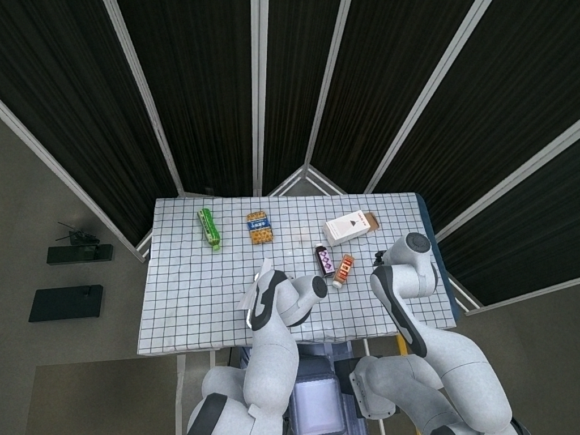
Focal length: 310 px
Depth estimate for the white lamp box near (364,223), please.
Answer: About 1.52 meters.
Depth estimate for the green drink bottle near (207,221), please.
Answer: About 1.47 meters.
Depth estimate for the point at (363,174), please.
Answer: About 2.03 meters.
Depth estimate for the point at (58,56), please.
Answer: About 1.01 meters.
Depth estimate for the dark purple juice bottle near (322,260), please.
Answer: About 1.45 meters.
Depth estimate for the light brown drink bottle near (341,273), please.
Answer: About 1.43 meters.
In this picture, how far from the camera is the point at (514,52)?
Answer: About 1.09 meters.
